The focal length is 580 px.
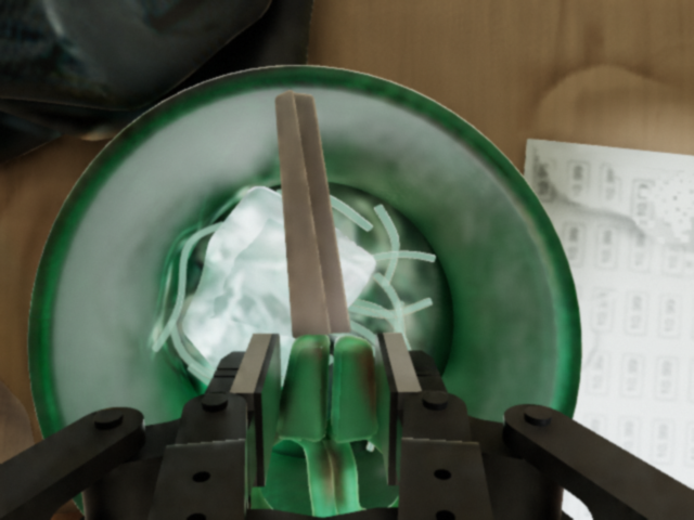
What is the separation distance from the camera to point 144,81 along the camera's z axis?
0.677ft

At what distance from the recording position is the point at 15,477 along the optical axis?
90 millimetres

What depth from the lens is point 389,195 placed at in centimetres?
25.8

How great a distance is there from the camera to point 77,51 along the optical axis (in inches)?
7.71

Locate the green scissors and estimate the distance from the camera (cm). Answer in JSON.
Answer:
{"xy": [316, 296], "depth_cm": 14.9}

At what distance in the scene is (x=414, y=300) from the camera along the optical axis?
268 mm

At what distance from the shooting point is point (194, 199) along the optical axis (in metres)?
0.232

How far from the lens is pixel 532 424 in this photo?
105 mm

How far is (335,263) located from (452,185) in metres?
0.071

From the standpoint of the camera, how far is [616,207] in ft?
0.905

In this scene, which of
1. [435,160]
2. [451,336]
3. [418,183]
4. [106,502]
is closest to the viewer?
[106,502]

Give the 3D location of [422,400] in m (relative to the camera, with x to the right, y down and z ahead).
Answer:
(0.015, 0.027, 0.112)

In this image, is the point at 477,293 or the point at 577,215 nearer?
the point at 477,293

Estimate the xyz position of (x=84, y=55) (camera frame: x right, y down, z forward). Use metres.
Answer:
(-0.089, -0.069, 0.197)

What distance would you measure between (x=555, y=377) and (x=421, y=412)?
0.077 metres

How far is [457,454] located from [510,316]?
4.91 inches

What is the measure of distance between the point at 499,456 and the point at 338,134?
0.442ft

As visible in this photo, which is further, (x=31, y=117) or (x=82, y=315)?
(x=31, y=117)
